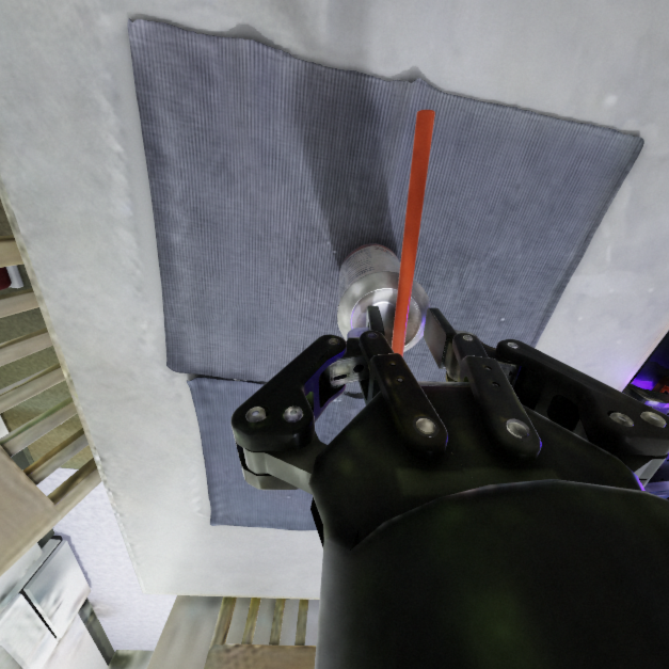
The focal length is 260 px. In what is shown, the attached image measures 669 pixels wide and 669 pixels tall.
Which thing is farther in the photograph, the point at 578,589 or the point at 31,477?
the point at 31,477

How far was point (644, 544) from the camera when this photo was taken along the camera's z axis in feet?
0.10

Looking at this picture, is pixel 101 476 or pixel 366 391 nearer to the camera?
pixel 366 391

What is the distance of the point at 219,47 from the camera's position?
0.19 metres

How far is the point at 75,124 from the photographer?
0.23 m

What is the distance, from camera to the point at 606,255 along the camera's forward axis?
0.25 metres

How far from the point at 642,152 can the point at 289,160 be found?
0.33 meters

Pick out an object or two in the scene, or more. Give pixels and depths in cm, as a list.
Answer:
- red straw [410,257]: 14.0 cm

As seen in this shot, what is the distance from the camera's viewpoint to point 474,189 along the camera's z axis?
0.750 ft

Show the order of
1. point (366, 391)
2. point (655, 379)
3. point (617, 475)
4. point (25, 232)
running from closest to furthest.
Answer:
point (617, 475) → point (366, 391) → point (25, 232) → point (655, 379)

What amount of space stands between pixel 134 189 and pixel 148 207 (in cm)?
1.8

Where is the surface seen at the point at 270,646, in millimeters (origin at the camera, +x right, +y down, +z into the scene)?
(-135, 724, 713)

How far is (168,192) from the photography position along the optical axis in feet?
0.82

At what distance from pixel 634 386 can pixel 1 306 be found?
845mm

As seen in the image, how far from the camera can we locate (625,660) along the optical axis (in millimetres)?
24

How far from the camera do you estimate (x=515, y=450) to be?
2.58 inches

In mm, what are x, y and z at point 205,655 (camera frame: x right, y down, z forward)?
(-470, 1218, 1192)

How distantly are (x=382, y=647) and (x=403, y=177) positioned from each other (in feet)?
0.91
